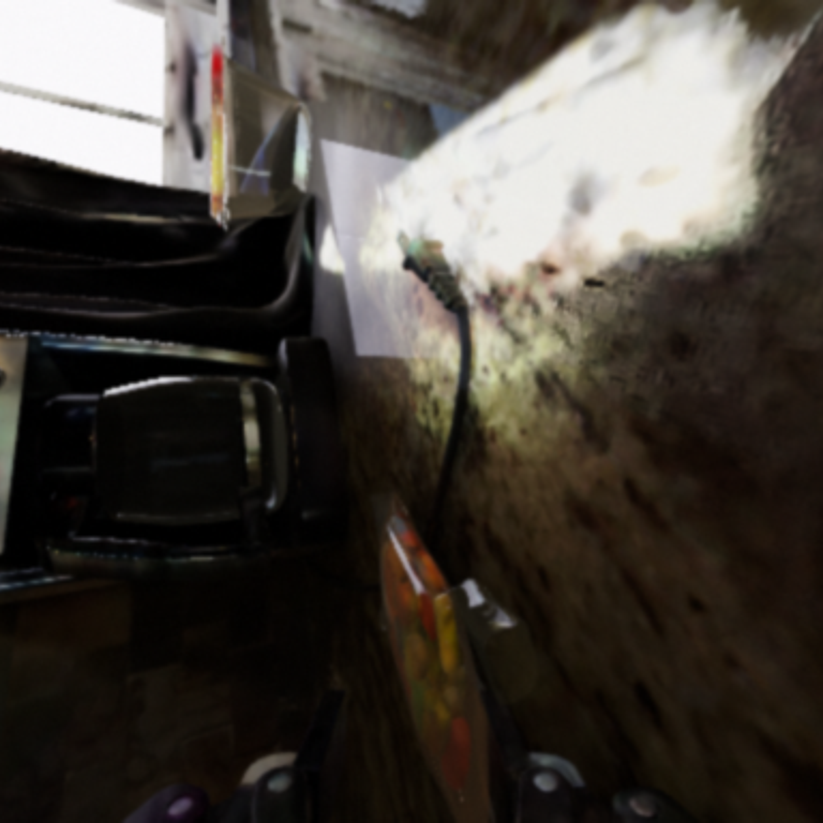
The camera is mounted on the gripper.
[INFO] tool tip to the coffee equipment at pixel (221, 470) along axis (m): 0.193
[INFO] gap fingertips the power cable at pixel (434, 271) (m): 0.168
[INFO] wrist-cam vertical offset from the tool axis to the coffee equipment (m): up: 0.076
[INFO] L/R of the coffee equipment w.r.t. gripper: left
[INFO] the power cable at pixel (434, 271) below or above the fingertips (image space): above
